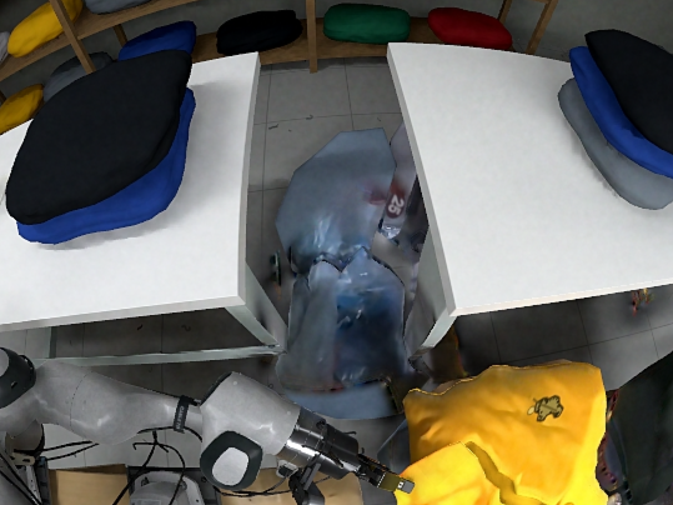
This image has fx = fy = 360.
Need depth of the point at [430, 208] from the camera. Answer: 531 mm
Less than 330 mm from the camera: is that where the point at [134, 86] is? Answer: no
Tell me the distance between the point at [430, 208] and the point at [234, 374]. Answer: 378 mm
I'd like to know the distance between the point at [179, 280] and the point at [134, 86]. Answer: 311 mm
